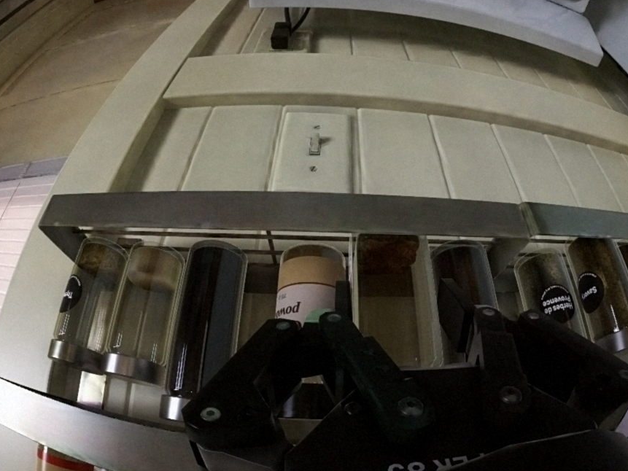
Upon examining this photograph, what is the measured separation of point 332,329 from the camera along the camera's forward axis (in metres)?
0.113

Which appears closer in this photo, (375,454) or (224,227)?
(375,454)

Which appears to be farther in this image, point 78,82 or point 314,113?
point 78,82

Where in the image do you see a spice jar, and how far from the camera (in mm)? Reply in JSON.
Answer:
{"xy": [154, 272], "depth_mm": 200}

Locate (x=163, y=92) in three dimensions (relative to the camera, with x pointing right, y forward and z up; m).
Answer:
(-0.184, 0.353, 0.171)

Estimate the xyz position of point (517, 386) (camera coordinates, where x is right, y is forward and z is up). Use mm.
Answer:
(52, 69, -39)

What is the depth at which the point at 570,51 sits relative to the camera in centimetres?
38.9

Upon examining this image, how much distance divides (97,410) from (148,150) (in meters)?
0.258

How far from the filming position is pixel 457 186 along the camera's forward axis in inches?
11.67

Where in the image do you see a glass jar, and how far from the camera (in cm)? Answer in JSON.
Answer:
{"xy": [225, 271], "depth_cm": 19.7}

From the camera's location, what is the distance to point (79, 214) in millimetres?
172

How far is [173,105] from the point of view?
14.18 inches

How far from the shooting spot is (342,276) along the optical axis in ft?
0.665

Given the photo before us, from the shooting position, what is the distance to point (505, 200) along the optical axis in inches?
11.36

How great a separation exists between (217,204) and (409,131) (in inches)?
9.58

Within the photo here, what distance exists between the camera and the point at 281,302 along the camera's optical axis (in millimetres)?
191

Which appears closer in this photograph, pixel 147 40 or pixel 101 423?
pixel 101 423

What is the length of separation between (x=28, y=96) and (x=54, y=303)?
2.827 ft

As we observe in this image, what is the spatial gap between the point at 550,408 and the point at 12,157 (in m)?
0.891
